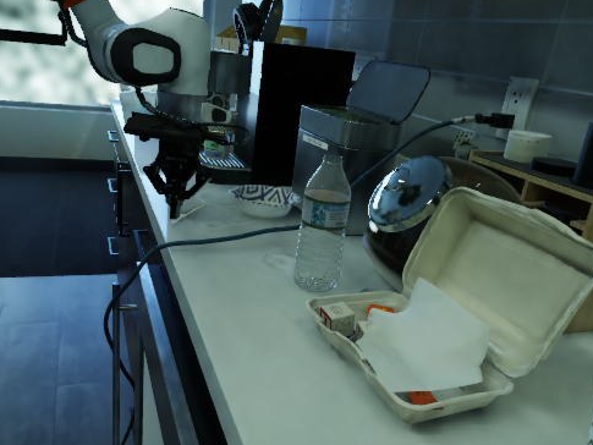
<question>Quick one: depth of the clear water bottle seen at [328, 216]?
A) 1131 millimeters
B) 496 millimeters
C) 1707 millimeters
D) 749 millimeters</question>
<answer>D)</answer>
<question>The short white cylinder seen at [523, 150] — depth?
A) 2603 millimeters
B) 514 millimeters
C) 1516 millimeters
D) 882 millimeters</question>
<answer>D)</answer>
<question>Could you check if the paper napkin seen at [441, 325] is closer to the camera than 370 millimeters?
A) Yes
B) No</question>
<answer>B)</answer>
<question>distance camera point [476, 347]
A) 2445 millimeters
B) 1511 millimeters
C) 577 millimeters
D) 934 millimeters</question>
<answer>C)</answer>
<question>which of point [157, 391] and point [340, 150] does the camera see from farther away
A) point [157, 391]
B) point [340, 150]</question>
<answer>B)</answer>
<question>Of point [437, 4] and point [468, 281], which one is farther from the camera?
A) point [437, 4]
B) point [468, 281]</question>
<answer>A)</answer>
<question>Point [566, 443] or point [146, 202]: which one is farther away from the camera?
A) point [566, 443]
B) point [146, 202]</question>
<answer>B)</answer>
<question>Q: distance between the paper napkin seen at [441, 325] and the clear water bottle seen at [328, 216]?
A) 372 millimeters
B) 130 millimeters
C) 220 millimeters</question>
<answer>C)</answer>
